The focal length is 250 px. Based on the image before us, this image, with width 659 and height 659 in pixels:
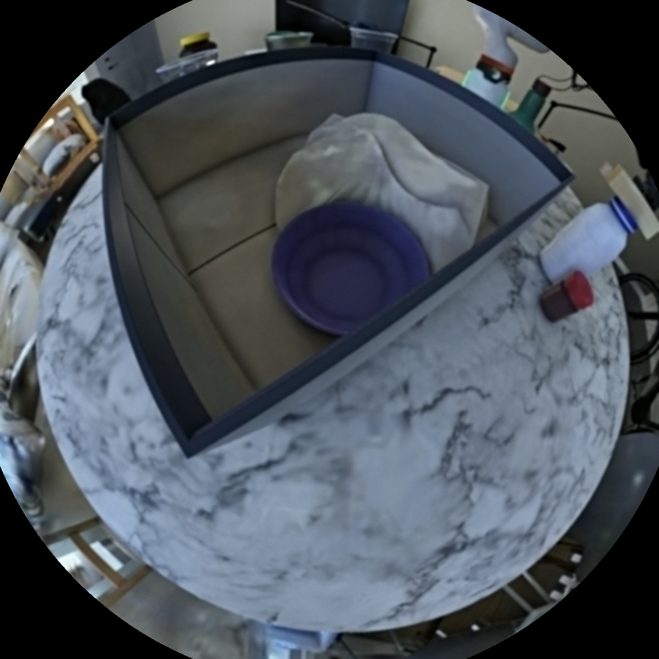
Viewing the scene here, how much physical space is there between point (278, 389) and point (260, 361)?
11.6 cm

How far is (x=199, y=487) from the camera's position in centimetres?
12.6

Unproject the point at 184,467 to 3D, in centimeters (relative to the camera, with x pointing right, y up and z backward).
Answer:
(-9.9, -9.4, -12.9)

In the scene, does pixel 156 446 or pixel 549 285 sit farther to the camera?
pixel 549 285

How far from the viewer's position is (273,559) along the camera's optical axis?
0.370 feet

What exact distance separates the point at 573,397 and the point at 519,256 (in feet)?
0.55

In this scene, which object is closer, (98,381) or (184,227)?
(98,381)

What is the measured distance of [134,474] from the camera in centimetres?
12.0

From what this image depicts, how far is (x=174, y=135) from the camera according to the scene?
147 mm

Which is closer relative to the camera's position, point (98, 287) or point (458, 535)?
point (458, 535)

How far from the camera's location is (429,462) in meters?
0.14

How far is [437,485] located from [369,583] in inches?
3.68

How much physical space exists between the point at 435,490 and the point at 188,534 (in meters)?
0.18

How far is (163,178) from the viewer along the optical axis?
178mm

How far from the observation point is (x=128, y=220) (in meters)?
0.07

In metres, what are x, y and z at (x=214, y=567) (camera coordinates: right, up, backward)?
(-0.084, -0.174, -0.104)

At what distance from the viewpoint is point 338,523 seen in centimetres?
12.6
